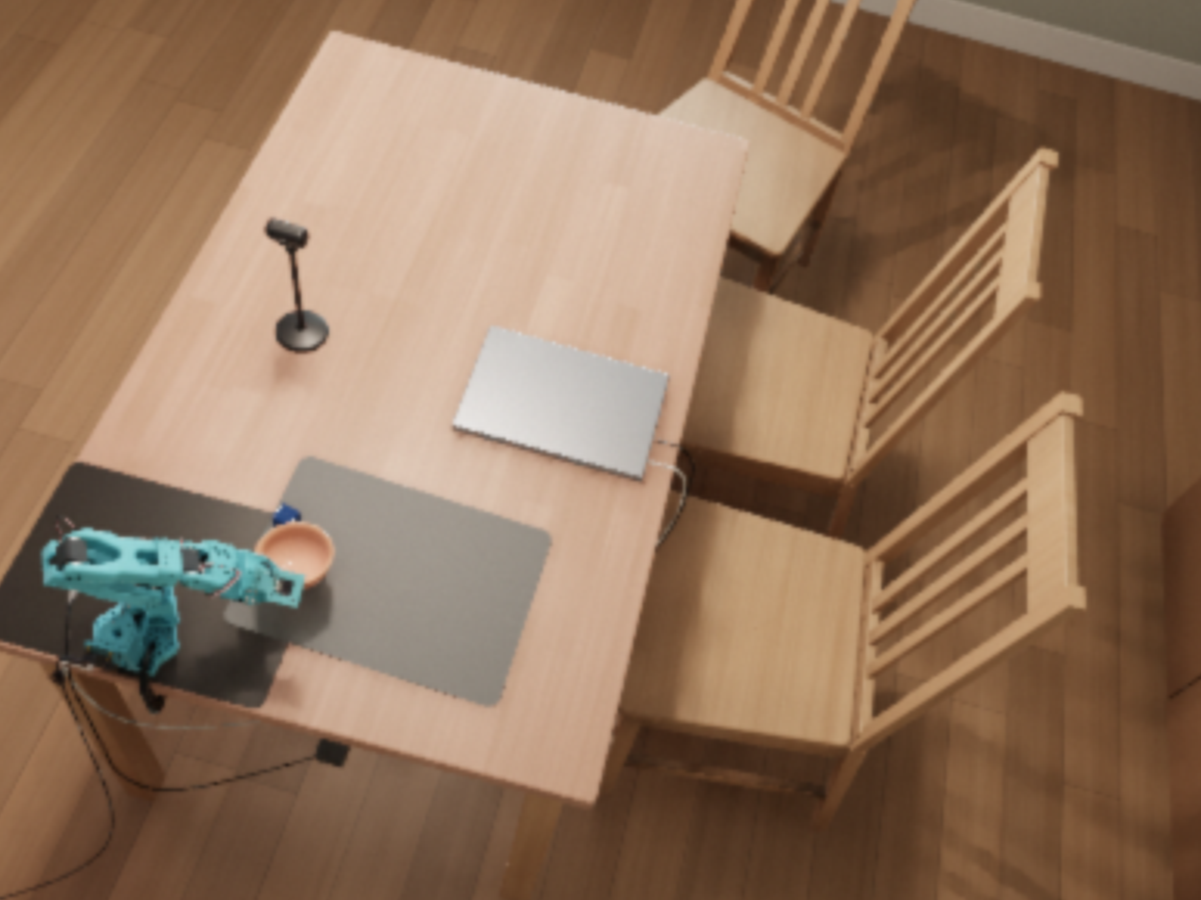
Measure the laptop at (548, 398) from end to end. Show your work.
True size ~ 30.3 cm
Endpoints: (469, 377), (654, 428)
Size in pixels = sqrt((654 - 469)**2 + (428 - 377)**2) = 192 px
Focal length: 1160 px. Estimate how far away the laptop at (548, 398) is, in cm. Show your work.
Distance = focal length * true size / size in pixels = 1160 * 30.3 / 192 = 183.1 cm
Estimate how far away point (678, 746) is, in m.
2.367
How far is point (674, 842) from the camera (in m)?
2.263
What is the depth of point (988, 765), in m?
2.434
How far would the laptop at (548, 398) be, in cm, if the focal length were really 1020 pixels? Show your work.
Distance = focal length * true size / size in pixels = 1020 * 30.3 / 192 = 161.0 cm
